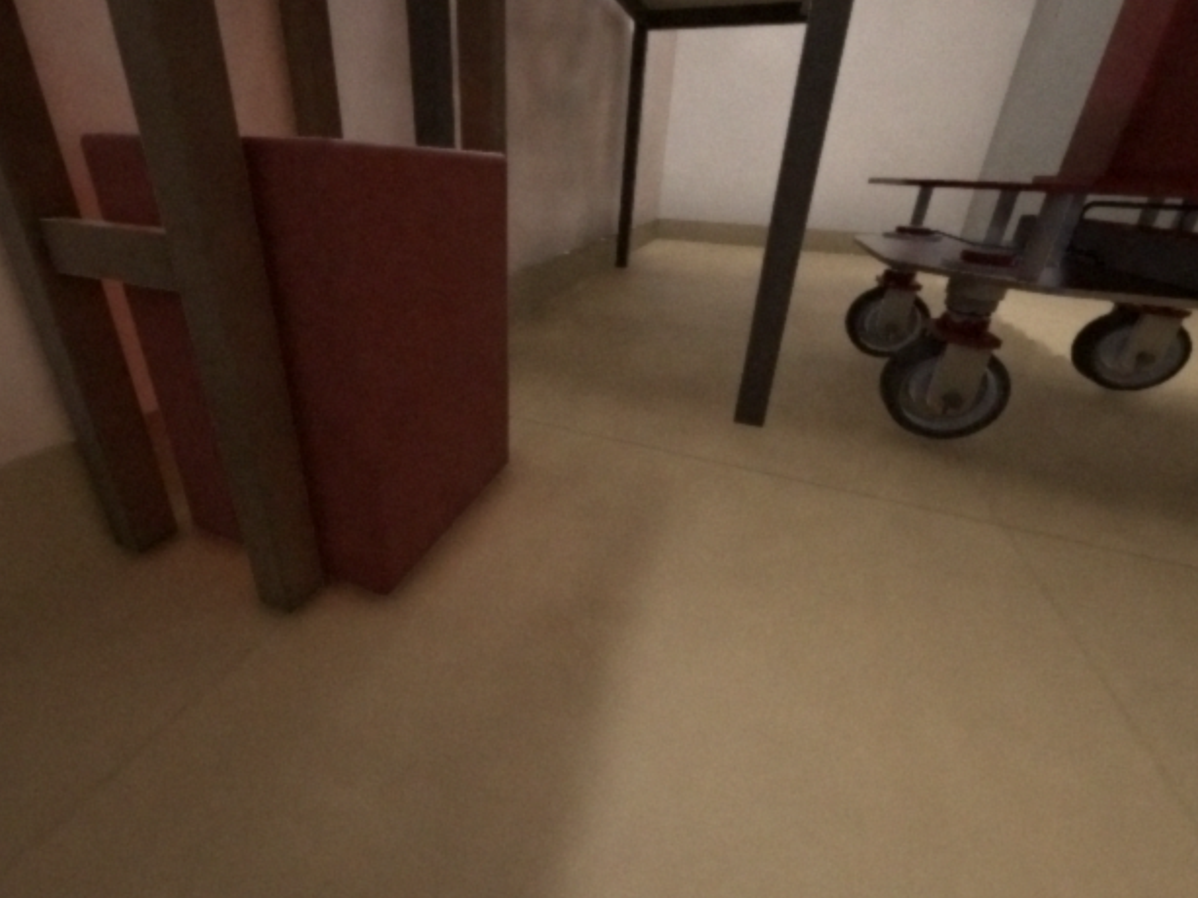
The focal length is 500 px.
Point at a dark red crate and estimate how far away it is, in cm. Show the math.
Position in the image: (399, 276)
Edges: (373, 142), (381, 595)
Apparent size = √((381 - 373)² + (595 - 142)²) = 453 px
Physical size ≈ 32.2 cm
Depth = focal length · physical size / apparent size = 500 · 32.2 / 453 = 35.5 cm
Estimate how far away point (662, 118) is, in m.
2.31
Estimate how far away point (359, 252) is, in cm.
30.4
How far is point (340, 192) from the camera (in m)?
0.28
